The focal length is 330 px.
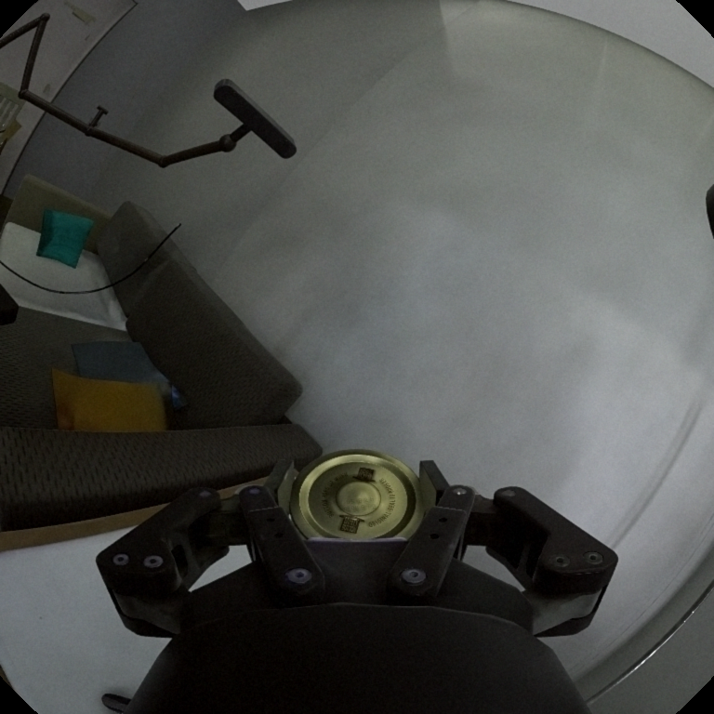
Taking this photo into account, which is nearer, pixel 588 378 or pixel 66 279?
pixel 588 378

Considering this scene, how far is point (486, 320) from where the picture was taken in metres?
0.744

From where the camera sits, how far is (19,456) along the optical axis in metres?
0.223

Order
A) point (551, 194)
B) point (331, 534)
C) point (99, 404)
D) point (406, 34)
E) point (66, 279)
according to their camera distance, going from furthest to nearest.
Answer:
point (406, 34)
point (66, 279)
point (551, 194)
point (99, 404)
point (331, 534)

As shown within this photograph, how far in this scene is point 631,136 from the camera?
2.007ft

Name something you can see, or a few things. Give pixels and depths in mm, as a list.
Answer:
- teal cushion (67, 250): 920 mm

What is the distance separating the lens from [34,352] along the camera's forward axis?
525 mm

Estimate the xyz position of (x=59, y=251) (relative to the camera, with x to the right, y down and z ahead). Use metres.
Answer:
(-1.184, -0.419, 0.883)

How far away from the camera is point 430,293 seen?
0.804 m

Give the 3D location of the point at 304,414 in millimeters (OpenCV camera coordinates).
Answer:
(-144, 157, 889)

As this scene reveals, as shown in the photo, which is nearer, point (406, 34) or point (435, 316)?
point (435, 316)

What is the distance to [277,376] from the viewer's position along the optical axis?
2.461 ft

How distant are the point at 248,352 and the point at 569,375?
760 mm

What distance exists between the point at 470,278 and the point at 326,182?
57.4 centimetres

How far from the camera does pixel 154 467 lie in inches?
15.61

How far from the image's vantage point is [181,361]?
79.5cm

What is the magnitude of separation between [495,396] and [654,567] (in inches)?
26.73

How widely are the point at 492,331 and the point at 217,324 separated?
689 millimetres
